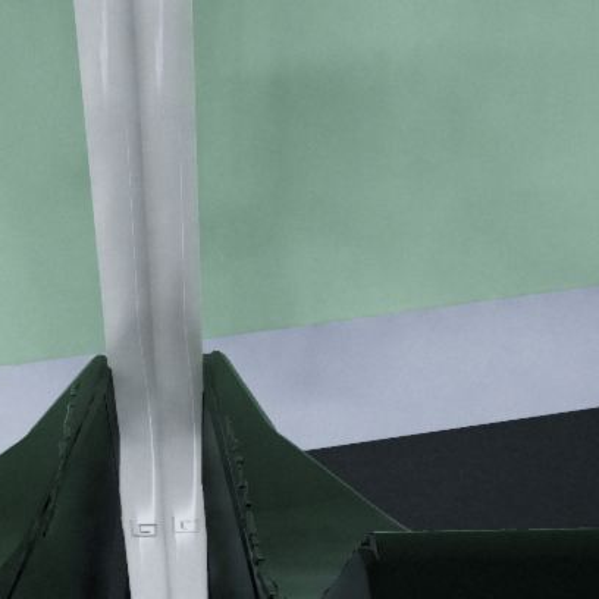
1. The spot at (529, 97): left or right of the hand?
right
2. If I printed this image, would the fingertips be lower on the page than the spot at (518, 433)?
no
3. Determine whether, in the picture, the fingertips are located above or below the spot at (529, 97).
below
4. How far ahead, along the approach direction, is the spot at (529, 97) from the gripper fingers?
around 0.026 m
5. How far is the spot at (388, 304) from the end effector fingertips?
around 0.058 m
